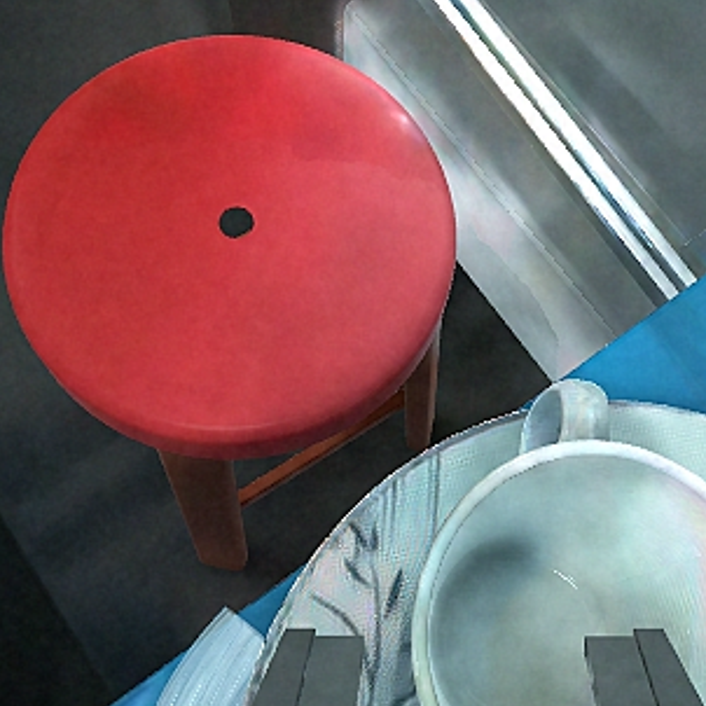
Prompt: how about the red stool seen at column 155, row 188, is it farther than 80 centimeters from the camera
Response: no

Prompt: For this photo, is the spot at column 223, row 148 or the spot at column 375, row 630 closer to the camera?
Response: the spot at column 375, row 630

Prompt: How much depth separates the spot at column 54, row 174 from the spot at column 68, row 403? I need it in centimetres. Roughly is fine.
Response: 41 centimeters

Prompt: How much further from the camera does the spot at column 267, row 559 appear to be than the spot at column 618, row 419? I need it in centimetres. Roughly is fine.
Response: 68 centimeters

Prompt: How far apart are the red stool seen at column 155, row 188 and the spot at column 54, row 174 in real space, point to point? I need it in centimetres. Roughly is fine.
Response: 6 centimeters

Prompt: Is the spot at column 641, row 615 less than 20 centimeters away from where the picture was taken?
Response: no

